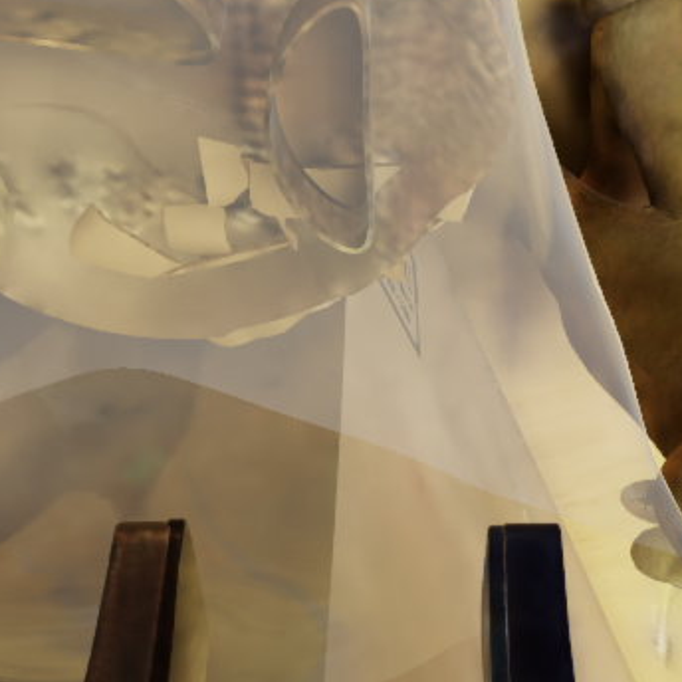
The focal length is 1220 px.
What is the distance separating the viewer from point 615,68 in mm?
318

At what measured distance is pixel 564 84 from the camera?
0.372m

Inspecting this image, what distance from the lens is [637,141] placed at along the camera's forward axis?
0.319 m

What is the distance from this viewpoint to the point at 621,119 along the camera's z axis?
321 mm

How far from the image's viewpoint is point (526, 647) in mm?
108

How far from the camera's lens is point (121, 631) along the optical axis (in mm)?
110

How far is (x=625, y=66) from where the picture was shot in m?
0.316

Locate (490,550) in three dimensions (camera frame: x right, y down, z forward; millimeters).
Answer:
(14, 20, 116)

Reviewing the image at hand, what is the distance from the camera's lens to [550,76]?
1.216ft

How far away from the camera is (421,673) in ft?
0.848
